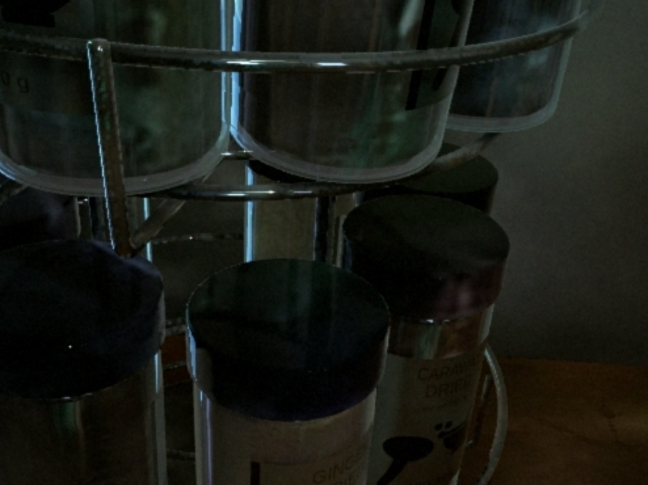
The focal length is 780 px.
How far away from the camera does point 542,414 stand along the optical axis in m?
0.313

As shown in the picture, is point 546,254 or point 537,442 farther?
point 546,254

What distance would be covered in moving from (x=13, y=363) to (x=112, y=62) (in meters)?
0.074

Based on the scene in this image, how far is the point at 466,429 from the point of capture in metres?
0.224

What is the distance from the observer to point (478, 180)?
234 millimetres

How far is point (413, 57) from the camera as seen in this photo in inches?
4.53

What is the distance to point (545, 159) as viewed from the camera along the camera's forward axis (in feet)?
1.078

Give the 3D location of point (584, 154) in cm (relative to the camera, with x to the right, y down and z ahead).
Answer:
(11.0, -3.7, 32.6)

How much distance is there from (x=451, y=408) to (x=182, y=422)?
0.386 ft

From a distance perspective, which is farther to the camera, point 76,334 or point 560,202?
point 560,202

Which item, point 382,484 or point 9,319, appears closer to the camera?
point 9,319

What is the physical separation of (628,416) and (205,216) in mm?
201

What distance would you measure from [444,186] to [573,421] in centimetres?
13.8

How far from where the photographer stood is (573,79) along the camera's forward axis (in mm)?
312

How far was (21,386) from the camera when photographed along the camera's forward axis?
15.6 cm

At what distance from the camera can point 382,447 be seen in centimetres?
21.5

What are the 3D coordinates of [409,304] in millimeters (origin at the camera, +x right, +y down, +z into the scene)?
(21, 15, 189)
